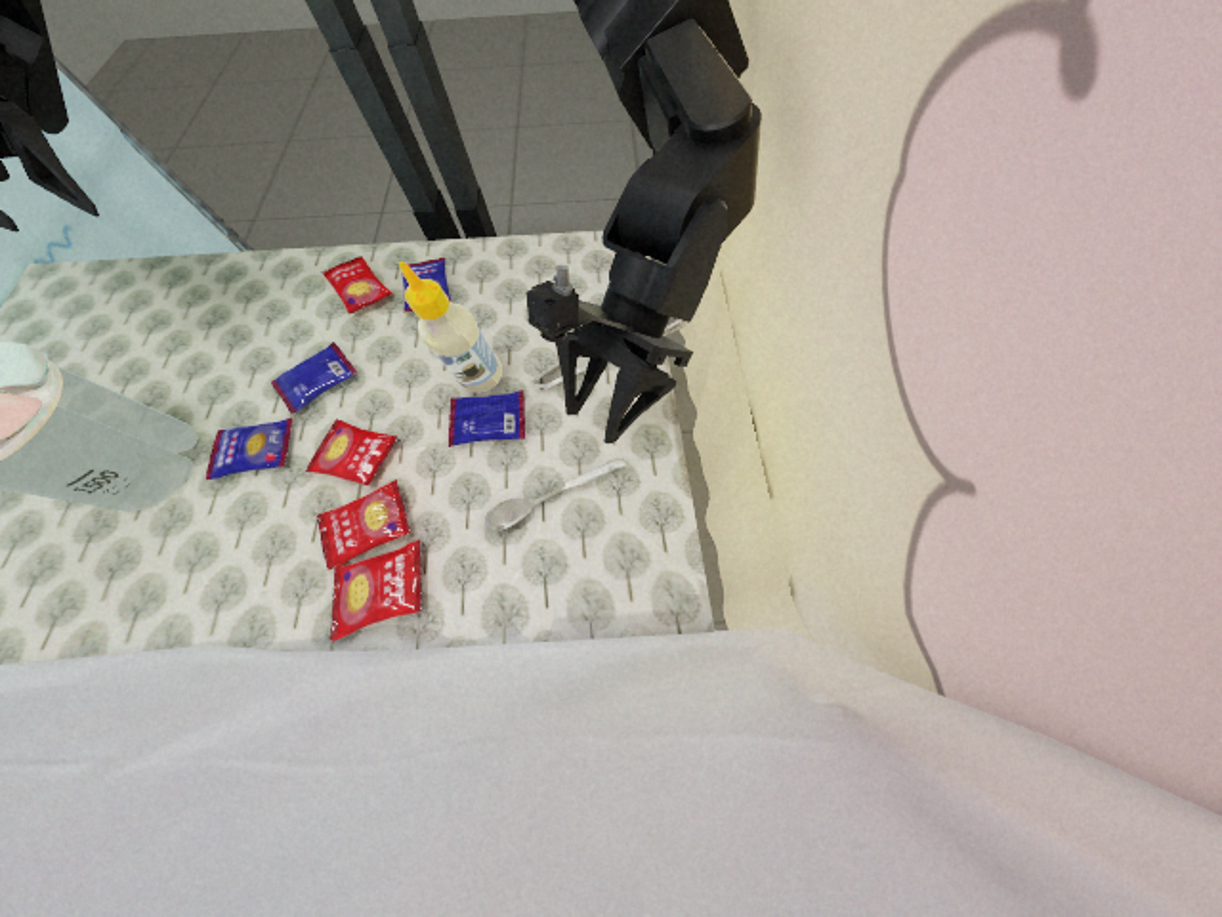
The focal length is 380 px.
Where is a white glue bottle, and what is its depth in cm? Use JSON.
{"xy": [449, 344], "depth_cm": 41.2}
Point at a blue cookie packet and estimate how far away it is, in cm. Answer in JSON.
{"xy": [258, 453], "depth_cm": 46.5}
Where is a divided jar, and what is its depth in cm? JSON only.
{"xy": [90, 442], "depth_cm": 38.0}
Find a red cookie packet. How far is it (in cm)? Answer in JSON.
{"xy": [382, 524], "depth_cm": 42.7}
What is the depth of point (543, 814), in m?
0.12
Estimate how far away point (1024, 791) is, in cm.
12.3
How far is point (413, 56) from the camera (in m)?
0.61
